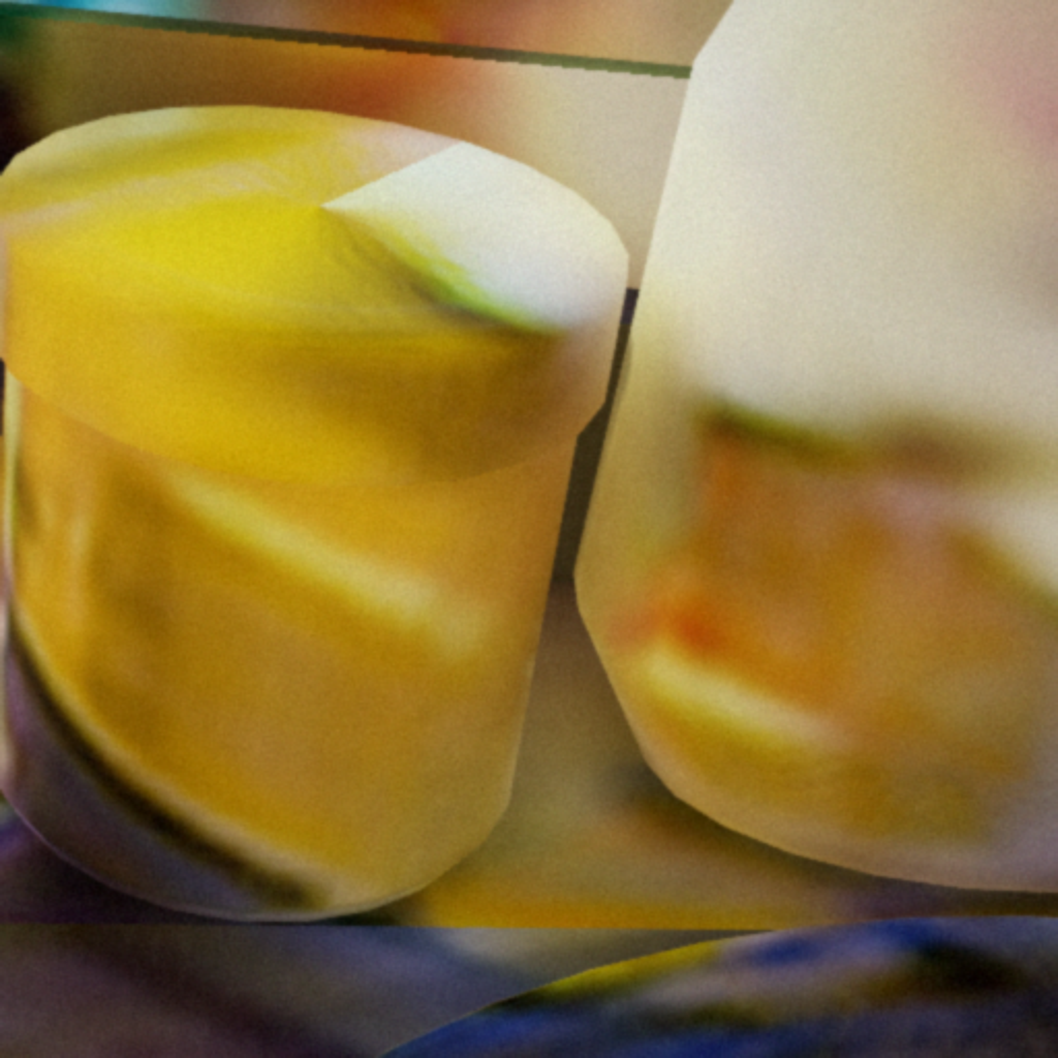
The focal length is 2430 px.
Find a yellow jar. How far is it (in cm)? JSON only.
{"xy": [275, 631], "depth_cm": 33.1}
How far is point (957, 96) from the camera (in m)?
0.333
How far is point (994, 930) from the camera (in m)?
0.377
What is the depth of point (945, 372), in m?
0.346
